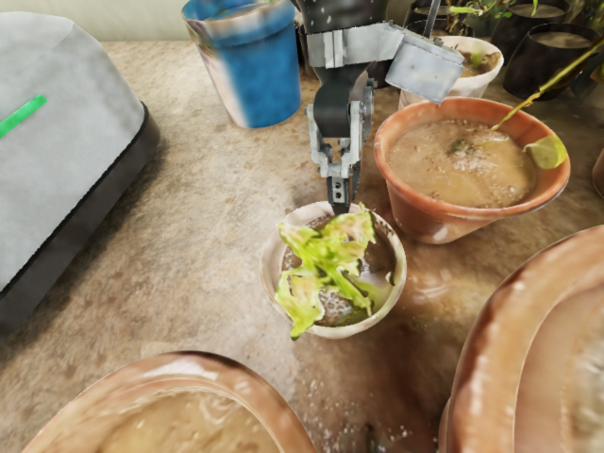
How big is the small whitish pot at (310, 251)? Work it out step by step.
True size ≈ 13.6 cm
Edge pixels: (268, 300), (397, 236)
Apparent size = √((397 - 268)² + (300 - 236)²) = 144 px
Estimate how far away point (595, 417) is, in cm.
10.8
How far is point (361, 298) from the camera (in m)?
0.18
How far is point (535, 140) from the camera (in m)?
0.29
